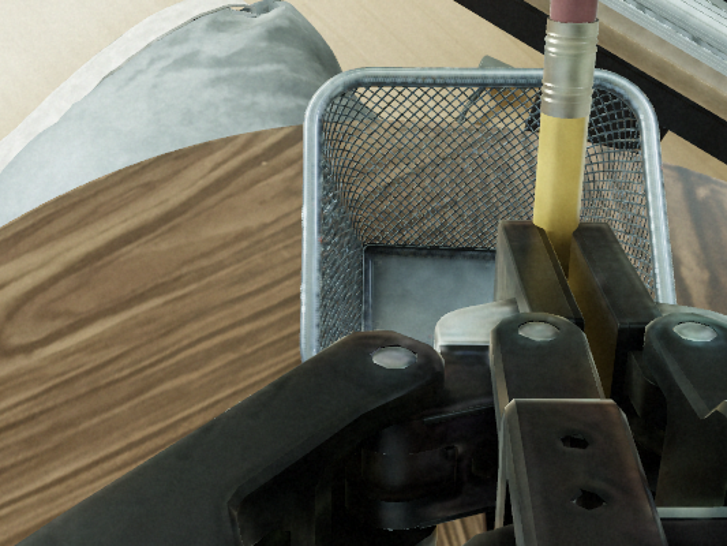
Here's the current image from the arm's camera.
1. Please report the distance between the lens and the yellow pencil @ x=554, y=194.
(A) 417 millimetres
(B) 159 millimetres
(C) 675 millimetres
(D) 258 millimetres
B
2. For this image, determine the depth of the grey mesh penholder @ x=329, y=262.
(A) 674 millimetres
(B) 311 millimetres
B
3. How far does the camera sit from the point at x=400, y=296?
(A) 385 millimetres
(B) 180 millimetres
A
